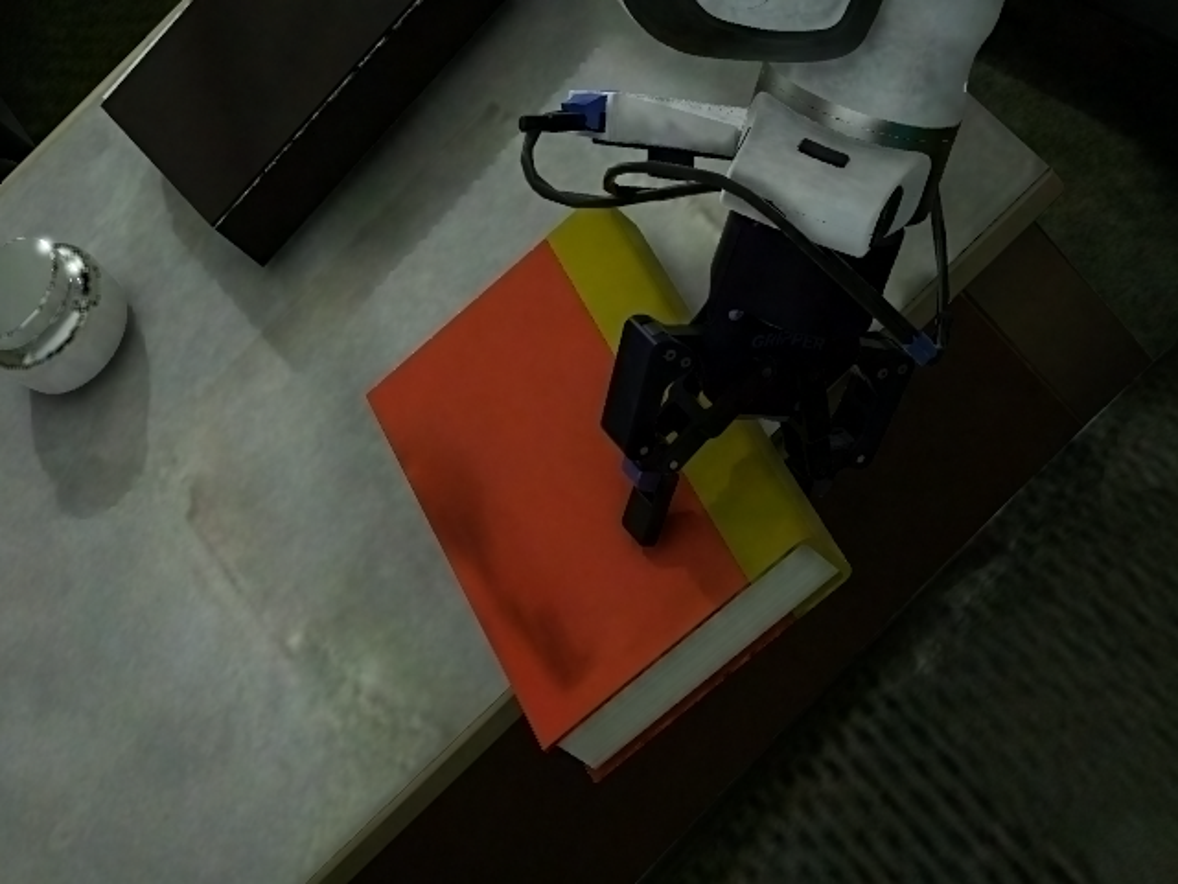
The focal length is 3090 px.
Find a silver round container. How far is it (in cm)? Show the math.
Pixel: (100, 306)
Endpoints: (39, 391), (99, 263)
Size in the image = sqrt((99 - 39)^2 + (391 - 263)^2) = 141 px
Physical size ≈ 7.8 cm
Depth = focal length * physical size / size in the image = 3090 * 7.8 / 141 = 170.9 cm
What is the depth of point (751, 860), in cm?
138.0
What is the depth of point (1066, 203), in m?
1.967
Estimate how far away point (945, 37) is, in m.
1.261
